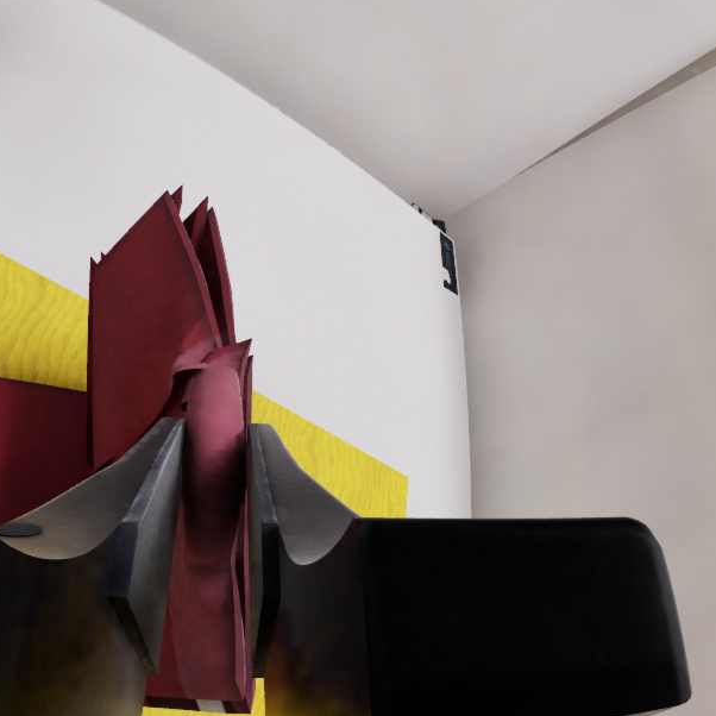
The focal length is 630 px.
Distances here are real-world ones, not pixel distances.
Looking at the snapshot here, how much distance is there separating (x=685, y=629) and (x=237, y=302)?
499 millimetres

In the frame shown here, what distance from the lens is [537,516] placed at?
63.5cm

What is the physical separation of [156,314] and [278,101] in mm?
694

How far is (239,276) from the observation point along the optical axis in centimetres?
57.4

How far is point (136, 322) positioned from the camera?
199 mm

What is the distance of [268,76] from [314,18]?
10.7 centimetres

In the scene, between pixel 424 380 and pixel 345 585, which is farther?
pixel 424 380

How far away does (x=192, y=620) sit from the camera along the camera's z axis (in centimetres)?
14.6

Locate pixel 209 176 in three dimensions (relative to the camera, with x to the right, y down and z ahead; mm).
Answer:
(-143, -185, 602)

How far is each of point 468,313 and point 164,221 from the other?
2.218 feet

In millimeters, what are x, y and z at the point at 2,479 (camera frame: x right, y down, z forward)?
(-169, 56, 261)

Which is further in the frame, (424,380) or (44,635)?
(424,380)

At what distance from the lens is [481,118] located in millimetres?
819

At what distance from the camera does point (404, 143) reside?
85.8cm

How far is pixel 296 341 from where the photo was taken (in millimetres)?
594

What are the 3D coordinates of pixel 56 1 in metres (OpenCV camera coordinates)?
(-0.303, -0.401, 0.553)

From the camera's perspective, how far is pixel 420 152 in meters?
0.87

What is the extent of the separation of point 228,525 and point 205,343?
0.05 m

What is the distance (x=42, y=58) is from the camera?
50.7cm

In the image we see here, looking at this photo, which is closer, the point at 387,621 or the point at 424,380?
the point at 387,621

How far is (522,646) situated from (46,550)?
0.162 ft
